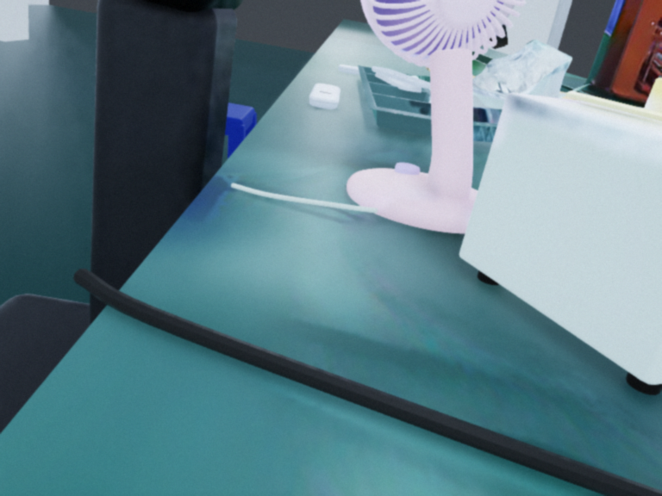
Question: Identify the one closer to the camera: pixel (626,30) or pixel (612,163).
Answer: pixel (612,163)

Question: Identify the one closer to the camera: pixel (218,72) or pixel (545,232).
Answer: pixel (545,232)

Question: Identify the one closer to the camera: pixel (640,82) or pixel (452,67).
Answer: pixel (452,67)

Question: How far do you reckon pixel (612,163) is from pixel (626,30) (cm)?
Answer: 164.0 centimetres

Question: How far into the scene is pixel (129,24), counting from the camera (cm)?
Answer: 68.4 centimetres

